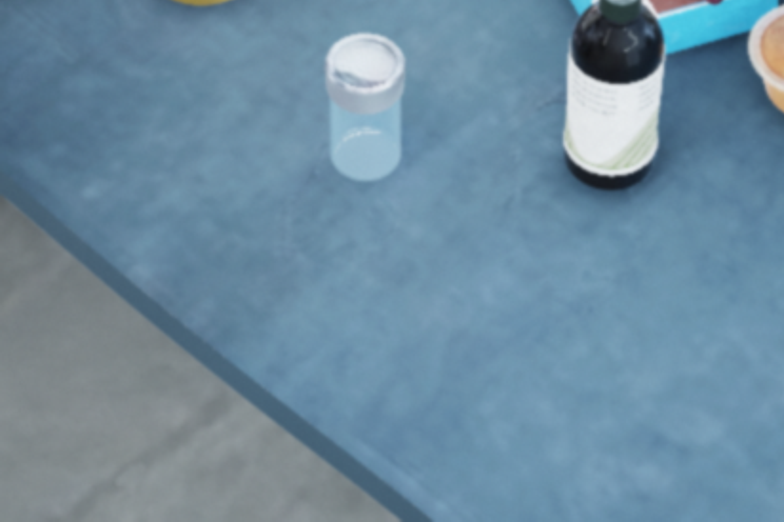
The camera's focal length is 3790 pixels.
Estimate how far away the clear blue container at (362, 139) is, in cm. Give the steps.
Real span ≈ 5.2 cm
Edges: (329, 139), (401, 139)
Span in the image = 401 - 329 = 72 px
Distance = focal length · real span / span in the image = 3790 · 5.2 / 72 = 273.7 cm
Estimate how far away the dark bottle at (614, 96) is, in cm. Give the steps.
Real span ≈ 6.6 cm
Edges: (567, 92), (660, 100)
Span in the image = √((660 - 567)² + (100 - 92)²) = 93 px
Distance = focal length · real span / span in the image = 3790 · 6.6 / 93 = 269.0 cm
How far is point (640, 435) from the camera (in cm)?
260.9
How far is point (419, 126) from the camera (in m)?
2.786
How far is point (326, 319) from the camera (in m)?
2.668
